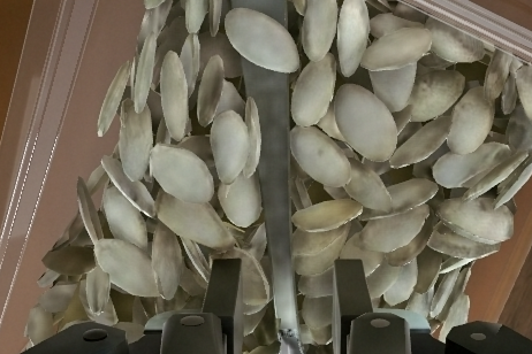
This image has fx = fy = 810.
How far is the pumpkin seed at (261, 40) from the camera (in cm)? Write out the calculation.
Physical size ~ 2.0 cm
Endpoints: (225, 16), (299, 65)
Size in pixels = sqrt((299 - 225)**2 + (65 - 16)**2) = 89 px
Depth = focal length * physical size / size in pixels = 810 * 2.0 / 89 = 18.2 cm
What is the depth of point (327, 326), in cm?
21.3
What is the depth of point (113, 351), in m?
0.15
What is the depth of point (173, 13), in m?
0.19
